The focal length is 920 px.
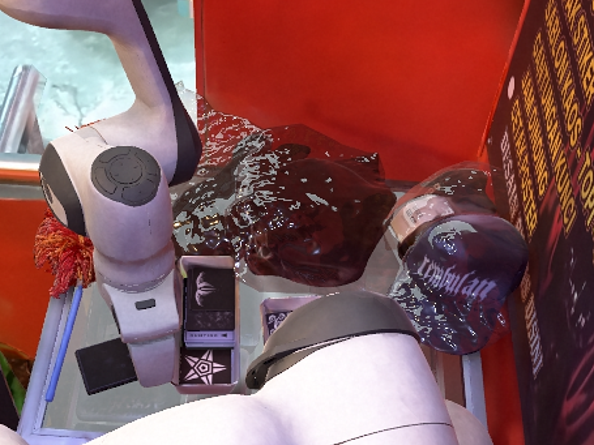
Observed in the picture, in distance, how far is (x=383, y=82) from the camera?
5.230 ft

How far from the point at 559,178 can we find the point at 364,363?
0.72 meters

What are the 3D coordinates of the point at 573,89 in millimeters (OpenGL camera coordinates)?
(354, 170, -1181)

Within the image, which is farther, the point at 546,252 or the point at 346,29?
the point at 346,29

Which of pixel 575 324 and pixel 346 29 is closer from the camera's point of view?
pixel 575 324

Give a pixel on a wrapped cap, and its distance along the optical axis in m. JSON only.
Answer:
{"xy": [474, 182], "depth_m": 1.304}

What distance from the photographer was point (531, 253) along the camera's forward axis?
1.32m

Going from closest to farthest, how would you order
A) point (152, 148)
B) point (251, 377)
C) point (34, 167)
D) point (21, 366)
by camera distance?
point (251, 377)
point (152, 148)
point (34, 167)
point (21, 366)

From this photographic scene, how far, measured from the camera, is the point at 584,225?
110.3 centimetres

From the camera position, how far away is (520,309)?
1356mm

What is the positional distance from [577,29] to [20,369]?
1619 mm

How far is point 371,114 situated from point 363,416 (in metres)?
1.14

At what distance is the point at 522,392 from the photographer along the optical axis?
4.305ft

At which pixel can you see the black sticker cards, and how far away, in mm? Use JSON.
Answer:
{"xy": [216, 326], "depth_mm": 1183}

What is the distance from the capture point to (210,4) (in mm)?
1463

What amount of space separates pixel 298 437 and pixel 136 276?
1.473 feet

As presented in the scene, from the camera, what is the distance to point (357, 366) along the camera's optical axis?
574 millimetres

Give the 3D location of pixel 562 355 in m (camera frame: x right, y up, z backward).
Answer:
(0.331, -0.166, -1.148)

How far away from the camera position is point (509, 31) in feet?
4.95
